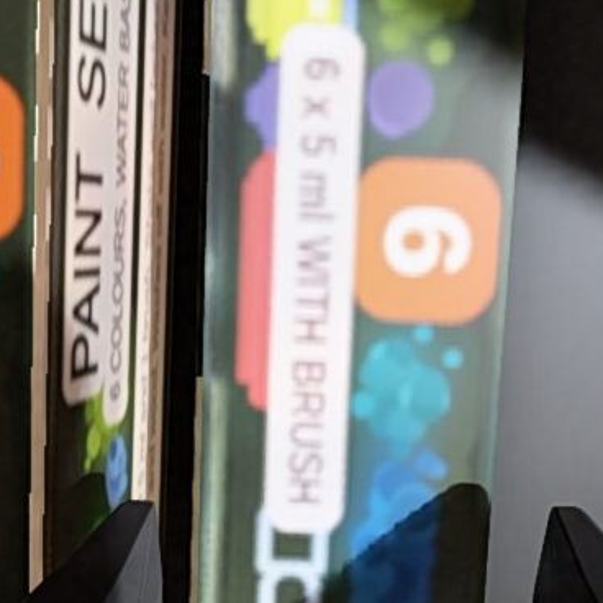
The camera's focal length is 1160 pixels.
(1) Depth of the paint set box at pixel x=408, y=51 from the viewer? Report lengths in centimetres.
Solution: 13 centimetres
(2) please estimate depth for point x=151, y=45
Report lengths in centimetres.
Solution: 15 centimetres
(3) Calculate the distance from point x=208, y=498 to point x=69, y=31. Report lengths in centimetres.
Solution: 5 centimetres
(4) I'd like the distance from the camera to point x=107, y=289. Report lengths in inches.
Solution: 6 inches
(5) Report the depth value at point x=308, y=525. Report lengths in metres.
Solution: 0.13 metres
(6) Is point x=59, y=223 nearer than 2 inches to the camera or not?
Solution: no
